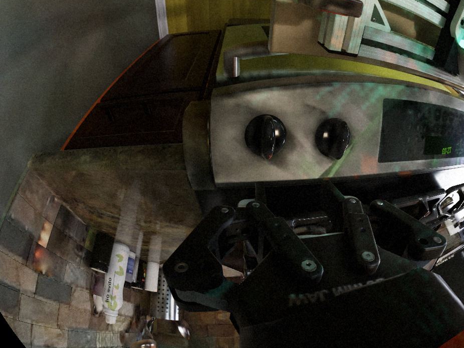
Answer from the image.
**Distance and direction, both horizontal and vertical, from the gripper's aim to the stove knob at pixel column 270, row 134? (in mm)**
16 millimetres to the left and 39 millimetres up.

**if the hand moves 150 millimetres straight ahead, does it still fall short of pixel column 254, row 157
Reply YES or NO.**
NO.

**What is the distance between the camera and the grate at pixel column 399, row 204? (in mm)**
292 millimetres.

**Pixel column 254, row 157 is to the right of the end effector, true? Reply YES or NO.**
NO.

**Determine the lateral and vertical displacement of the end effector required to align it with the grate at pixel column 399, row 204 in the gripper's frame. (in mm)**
218 millimetres to the right and 86 millimetres down.

